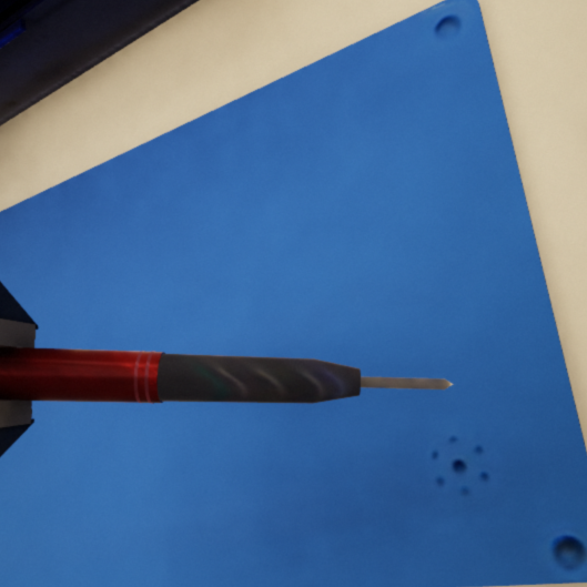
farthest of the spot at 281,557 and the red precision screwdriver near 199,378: The spot at 281,557
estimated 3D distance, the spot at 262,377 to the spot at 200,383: 0.6 inches
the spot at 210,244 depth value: 10.0 inches
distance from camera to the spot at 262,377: 5.7 inches
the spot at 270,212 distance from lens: 9.6 inches
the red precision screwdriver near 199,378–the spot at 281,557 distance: 4.3 inches
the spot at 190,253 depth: 10.2 inches
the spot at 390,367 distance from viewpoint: 8.3 inches
